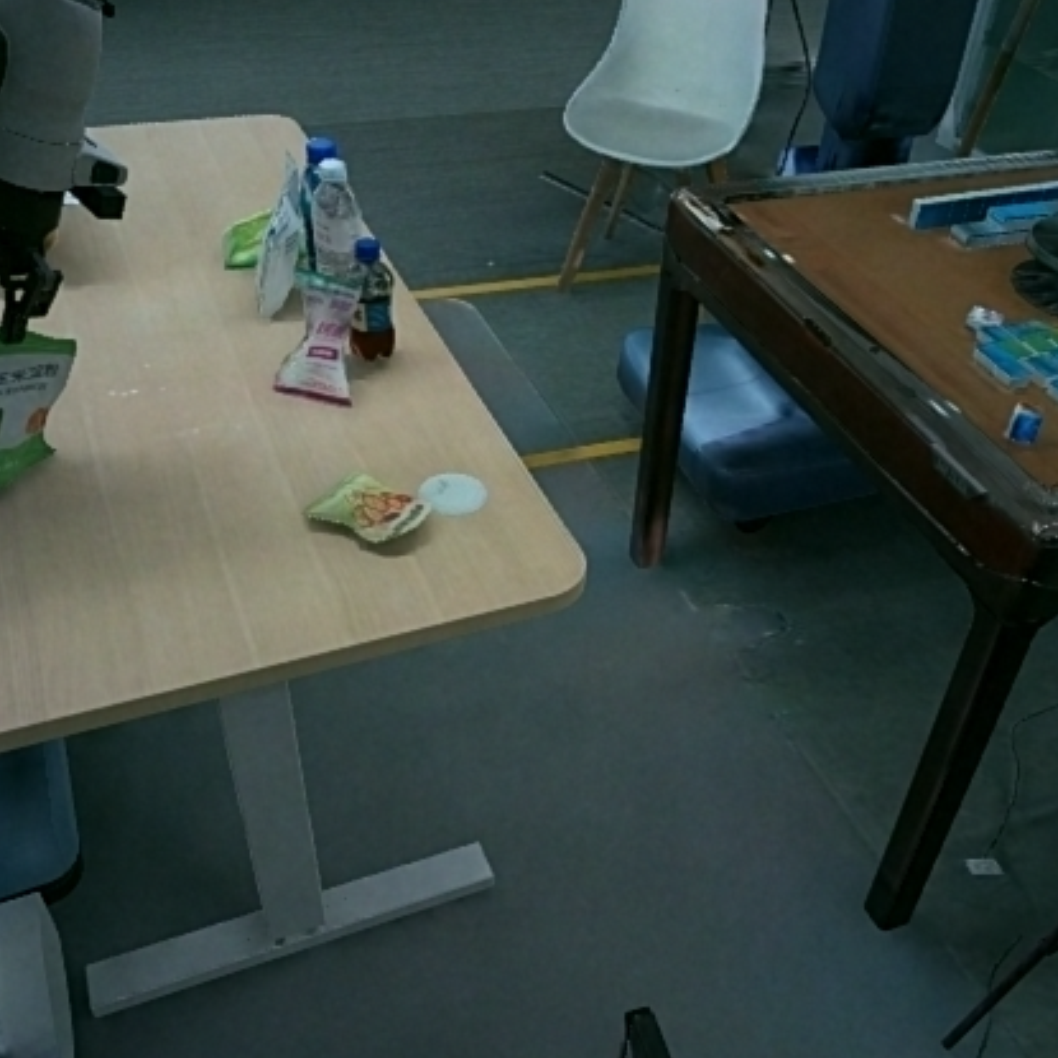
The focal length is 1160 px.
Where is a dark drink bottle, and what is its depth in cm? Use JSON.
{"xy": [363, 330], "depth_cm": 146.5}
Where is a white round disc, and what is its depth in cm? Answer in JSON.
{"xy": [467, 500], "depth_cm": 130.0}
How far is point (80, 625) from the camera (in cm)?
110.8
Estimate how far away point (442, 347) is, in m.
1.545
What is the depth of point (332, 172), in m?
1.418
